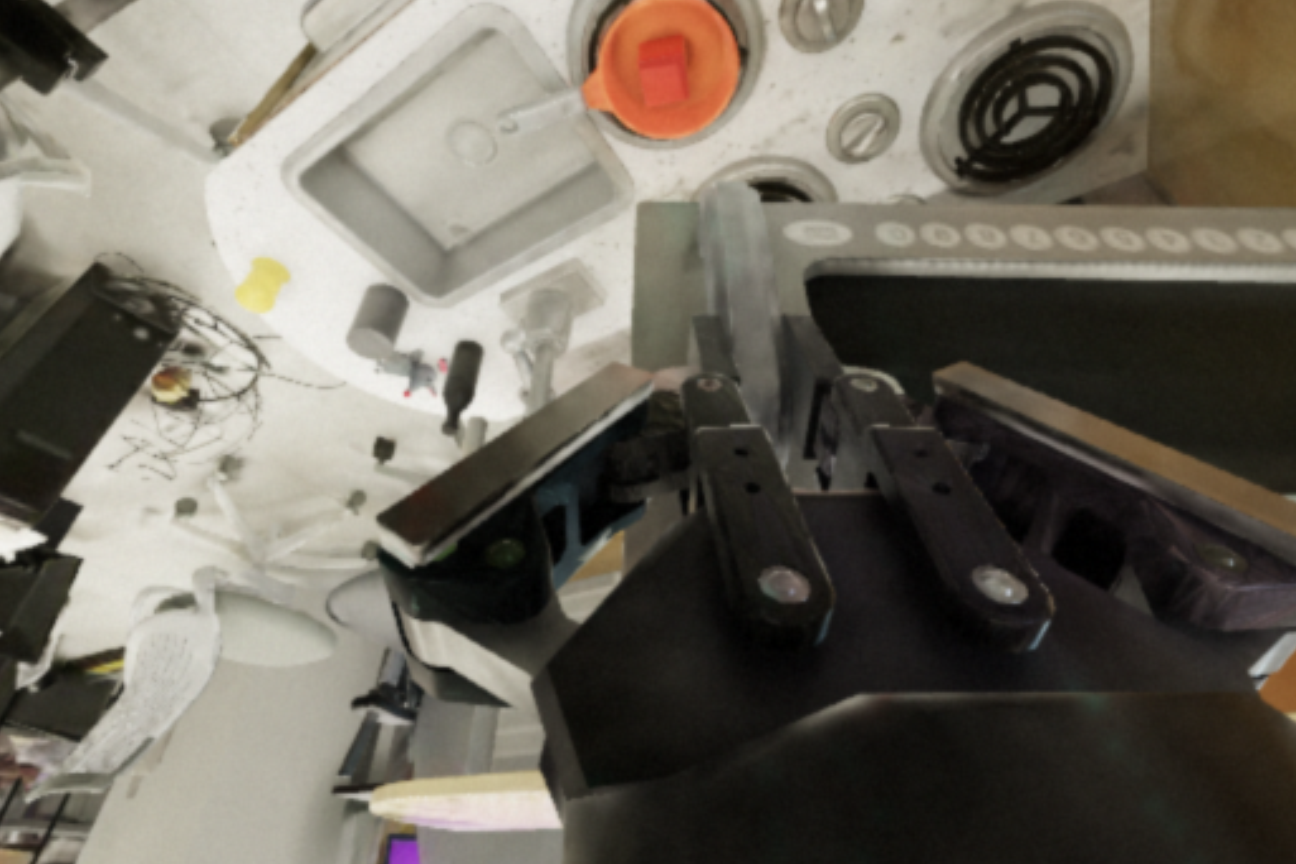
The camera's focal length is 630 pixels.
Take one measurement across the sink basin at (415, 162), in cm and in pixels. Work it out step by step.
Real size ≈ 18.3 cm
Edge pixels: (383, 78), (525, 266)
Size in pixels = √((525 − 383)² + (266 − 78)²) = 236 px
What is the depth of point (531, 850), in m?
1.501
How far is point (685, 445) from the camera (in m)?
0.124
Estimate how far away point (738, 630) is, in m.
0.076
